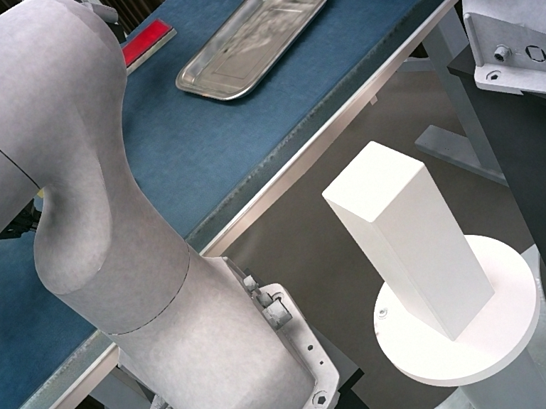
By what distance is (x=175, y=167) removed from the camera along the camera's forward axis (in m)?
1.023

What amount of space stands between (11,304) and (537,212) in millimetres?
741

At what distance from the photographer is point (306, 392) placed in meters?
0.645

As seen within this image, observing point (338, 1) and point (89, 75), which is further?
point (338, 1)

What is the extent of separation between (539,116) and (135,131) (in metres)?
0.615

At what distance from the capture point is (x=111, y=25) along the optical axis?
106.9cm

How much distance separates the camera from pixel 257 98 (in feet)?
3.373

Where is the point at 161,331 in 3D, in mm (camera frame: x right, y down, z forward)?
(-97, 110, 628)

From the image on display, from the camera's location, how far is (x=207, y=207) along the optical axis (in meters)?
0.927

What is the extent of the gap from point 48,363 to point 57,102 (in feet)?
1.570

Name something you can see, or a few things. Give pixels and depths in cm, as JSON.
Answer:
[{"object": "red flat box", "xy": [134, 48], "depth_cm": 130.6}, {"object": "silver tray", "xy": [207, 69], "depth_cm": 114.8}]

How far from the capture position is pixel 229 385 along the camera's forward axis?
62.0 centimetres

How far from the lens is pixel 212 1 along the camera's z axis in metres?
1.301

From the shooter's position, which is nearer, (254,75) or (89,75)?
(89,75)

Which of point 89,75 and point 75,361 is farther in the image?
point 75,361

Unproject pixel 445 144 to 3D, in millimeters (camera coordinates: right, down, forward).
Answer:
(432, -151, 1820)

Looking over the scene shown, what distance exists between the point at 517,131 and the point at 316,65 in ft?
0.947

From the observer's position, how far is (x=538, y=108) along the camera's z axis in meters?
0.795
